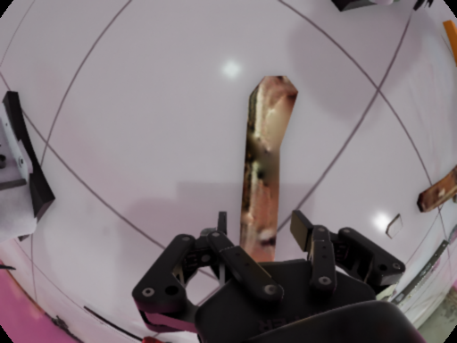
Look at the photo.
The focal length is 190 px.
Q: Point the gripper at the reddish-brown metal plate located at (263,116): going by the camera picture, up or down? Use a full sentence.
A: Judging by the wrist camera, the tool tip reaches alignment with the reddish-brown metal plate located at (263,116) by moving up.
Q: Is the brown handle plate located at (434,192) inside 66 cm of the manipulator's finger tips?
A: yes
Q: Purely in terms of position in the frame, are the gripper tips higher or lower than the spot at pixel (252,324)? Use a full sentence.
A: In the frame, the gripper tips appear higher than the spot at pixel (252,324).
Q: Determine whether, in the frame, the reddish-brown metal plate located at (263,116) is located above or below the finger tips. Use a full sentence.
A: In the frame, the reddish-brown metal plate located at (263,116) is above the finger tips.
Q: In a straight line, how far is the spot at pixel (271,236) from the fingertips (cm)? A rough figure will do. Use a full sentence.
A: The spot at pixel (271,236) sits 3 cm from the gripper's fingertips.
